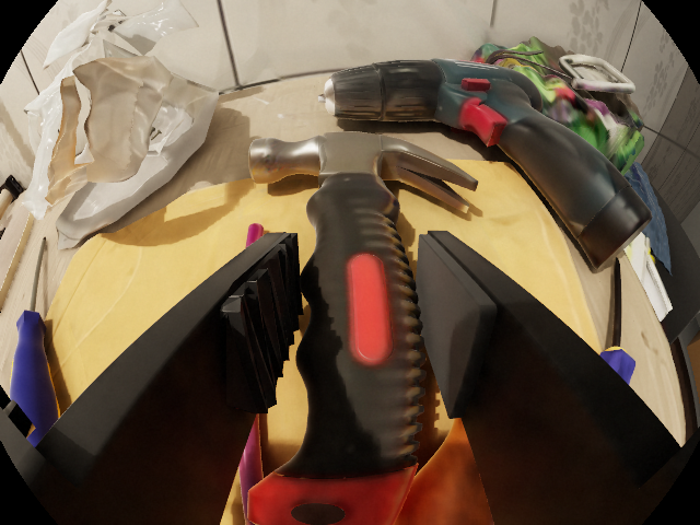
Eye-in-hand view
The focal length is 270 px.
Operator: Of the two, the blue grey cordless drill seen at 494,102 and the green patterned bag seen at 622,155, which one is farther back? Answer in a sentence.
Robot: Checking the blue grey cordless drill seen at 494,102 against the green patterned bag seen at 622,155, the farther from the camera turns out to be the green patterned bag.
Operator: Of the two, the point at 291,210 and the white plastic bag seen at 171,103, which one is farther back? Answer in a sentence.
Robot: Checking the point at 291,210 against the white plastic bag seen at 171,103, the farther from the camera turns out to be the white plastic bag seen at 171,103.
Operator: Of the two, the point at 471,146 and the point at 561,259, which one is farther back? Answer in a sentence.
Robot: Checking the point at 471,146 against the point at 561,259, the farther from the camera turns out to be the point at 471,146.
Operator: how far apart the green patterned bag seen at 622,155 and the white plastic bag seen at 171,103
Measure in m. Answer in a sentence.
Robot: A string stretched from the green patterned bag seen at 622,155 to the white plastic bag seen at 171,103 would measure 0.583 m.
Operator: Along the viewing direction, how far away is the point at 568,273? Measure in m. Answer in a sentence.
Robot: The z-distance from the camera to the point at 568,273 is 0.107 m.
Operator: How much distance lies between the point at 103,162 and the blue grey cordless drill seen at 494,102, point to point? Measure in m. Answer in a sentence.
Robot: Going straight from the point at 103,162 to the blue grey cordless drill seen at 494,102 covers 0.250 m.
